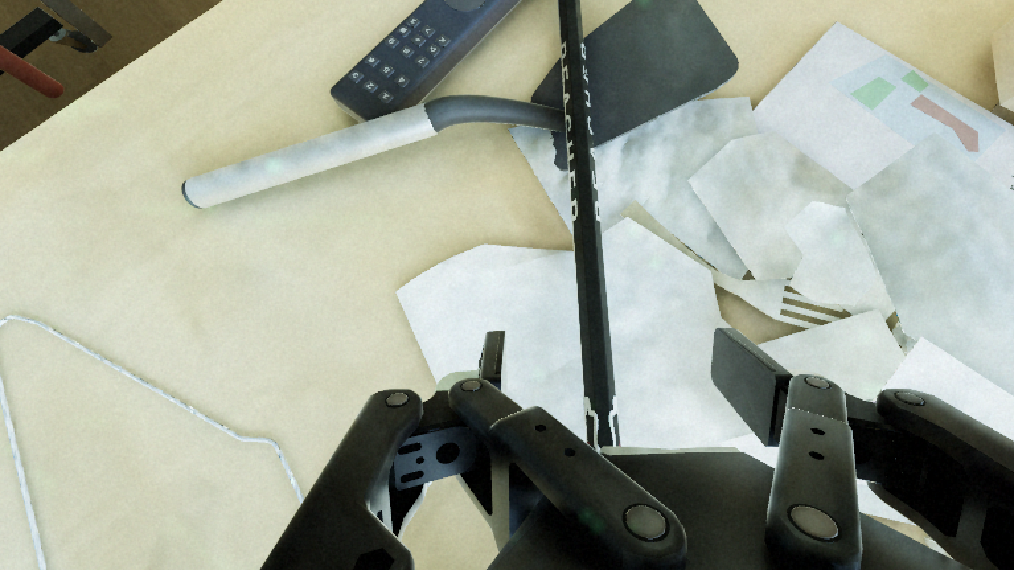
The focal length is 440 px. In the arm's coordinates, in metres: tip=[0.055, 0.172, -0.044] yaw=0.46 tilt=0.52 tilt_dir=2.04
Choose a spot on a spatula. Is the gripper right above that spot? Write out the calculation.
Spatula: at (653, 36)
Spot straight below the gripper: (590, 350)
Error right in the image: about 0.054 m
Error up in the image: about 0.197 m
Image right, in the arm's axes = (cos(yaw), sin(yaw)) = (cos(0.46), sin(0.46)) = (0.896, 0.444)
Image up, in the arm's axes = (-sin(yaw), cos(yaw)) = (-0.444, 0.896)
Move = error right * image right + error up * image up = 0.054 * (0.896, 0.444) + 0.197 * (-0.444, 0.896) = (-0.039, 0.200) m
New position = tip + move = (0.055, 0.172) + (-0.039, 0.200) = (0.016, 0.372) m
Distance to move = sqrt((-0.039)^2 + 0.200^2) = 0.204 m
Lined up (within 0.02 m)? 0.204 >= 0.02, so no
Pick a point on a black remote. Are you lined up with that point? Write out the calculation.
Black remote: at (393, 89)
Spot straight below the gripper: (590, 350)
Error right in the image: about -0.114 m
Error up in the image: about 0.168 m
Image right, in the arm's axes = (cos(yaw), sin(yaw)) = (cos(0.46), sin(0.46)) = (0.896, 0.444)
Image up, in the arm's axes = (-sin(yaw), cos(yaw)) = (-0.444, 0.896)
Move = error right * image right + error up * image up = -0.114 * (0.896, 0.444) + 0.168 * (-0.444, 0.896) = (-0.177, 0.100) m
New position = tip + move = (0.055, 0.172) + (-0.177, 0.100) = (-0.122, 0.272) m
Distance to move = sqrt((-0.177)^2 + 0.100^2) = 0.203 m
Lined up (within 0.02 m)? 0.203 >= 0.02, so no
